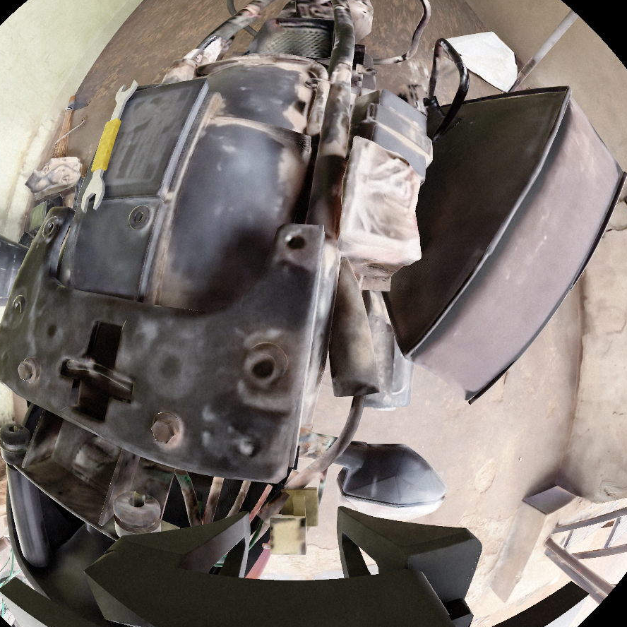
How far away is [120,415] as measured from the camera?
96mm

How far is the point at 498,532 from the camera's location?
0.924m

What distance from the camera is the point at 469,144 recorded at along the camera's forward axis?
27.0 centimetres

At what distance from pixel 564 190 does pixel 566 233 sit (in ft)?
0.130

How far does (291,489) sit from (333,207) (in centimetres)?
15.5

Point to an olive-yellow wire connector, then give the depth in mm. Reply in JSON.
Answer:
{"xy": [301, 503], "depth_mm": 109}

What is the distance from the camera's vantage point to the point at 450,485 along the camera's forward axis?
0.926 metres

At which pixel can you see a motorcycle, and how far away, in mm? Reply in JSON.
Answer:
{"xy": [239, 212], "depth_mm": 163}

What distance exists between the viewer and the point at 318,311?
150 mm

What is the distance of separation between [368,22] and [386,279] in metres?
0.583

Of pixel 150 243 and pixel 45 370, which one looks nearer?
pixel 45 370

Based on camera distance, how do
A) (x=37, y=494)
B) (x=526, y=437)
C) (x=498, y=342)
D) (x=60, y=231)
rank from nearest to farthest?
(x=37, y=494)
(x=60, y=231)
(x=498, y=342)
(x=526, y=437)

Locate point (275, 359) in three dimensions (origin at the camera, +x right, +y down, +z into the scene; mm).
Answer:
(-15, 18, 109)

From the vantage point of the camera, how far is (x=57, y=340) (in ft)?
0.343

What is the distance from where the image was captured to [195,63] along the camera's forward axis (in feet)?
0.739

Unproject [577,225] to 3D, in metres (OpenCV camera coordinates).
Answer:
(0.244, -0.081, 0.177)

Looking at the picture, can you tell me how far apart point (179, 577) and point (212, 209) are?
0.172m

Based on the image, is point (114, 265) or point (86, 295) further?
point (114, 265)

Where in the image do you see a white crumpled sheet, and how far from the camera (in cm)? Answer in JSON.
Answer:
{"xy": [496, 67], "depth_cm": 92.1}

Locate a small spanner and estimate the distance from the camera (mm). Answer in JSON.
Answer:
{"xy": [109, 137], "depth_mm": 140}

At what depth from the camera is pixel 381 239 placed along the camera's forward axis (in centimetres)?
14.7
